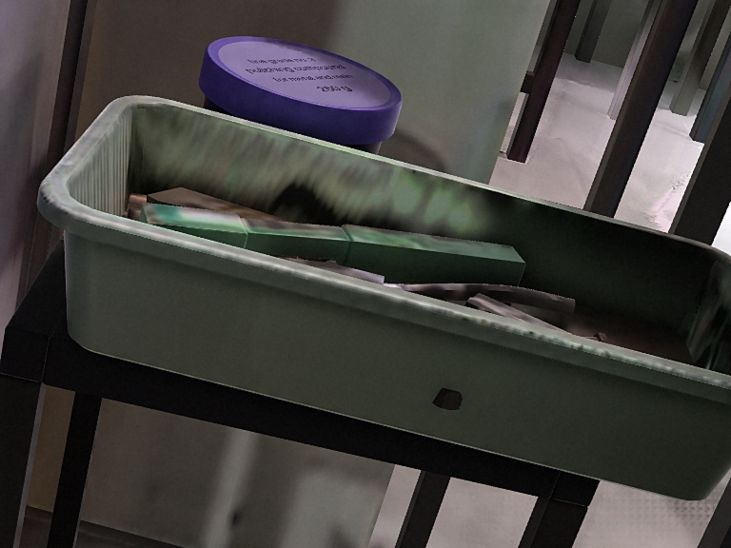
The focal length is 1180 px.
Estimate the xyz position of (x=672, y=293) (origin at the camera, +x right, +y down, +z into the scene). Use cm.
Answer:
(13.5, 0.9, 52.0)

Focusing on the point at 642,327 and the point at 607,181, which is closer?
the point at 642,327

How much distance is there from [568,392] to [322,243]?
116 millimetres

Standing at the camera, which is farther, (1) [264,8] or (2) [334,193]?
(1) [264,8]

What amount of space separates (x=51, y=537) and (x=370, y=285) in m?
0.43

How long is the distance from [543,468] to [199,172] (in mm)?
191

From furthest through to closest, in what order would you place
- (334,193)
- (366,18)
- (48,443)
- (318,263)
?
1. (48,443)
2. (366,18)
3. (334,193)
4. (318,263)

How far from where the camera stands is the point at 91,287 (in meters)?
0.41

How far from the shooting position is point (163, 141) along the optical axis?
1.651 feet

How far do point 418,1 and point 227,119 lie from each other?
0.29m

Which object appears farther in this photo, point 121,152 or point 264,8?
point 264,8

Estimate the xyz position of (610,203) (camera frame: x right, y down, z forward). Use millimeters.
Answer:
(308, -89, 1485)

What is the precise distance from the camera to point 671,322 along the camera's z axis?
0.52m

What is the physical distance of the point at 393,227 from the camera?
0.51m

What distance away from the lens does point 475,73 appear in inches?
30.37

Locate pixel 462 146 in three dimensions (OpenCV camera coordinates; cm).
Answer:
(6.5, -8.6, 79.2)

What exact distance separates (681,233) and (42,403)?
3.095 ft

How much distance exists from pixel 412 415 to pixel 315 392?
36 millimetres

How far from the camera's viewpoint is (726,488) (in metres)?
0.73

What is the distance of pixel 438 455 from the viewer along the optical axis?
447mm

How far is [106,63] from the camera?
31.06 inches

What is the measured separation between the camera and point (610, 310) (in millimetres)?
522

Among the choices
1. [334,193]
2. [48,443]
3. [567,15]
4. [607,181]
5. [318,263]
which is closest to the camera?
[318,263]
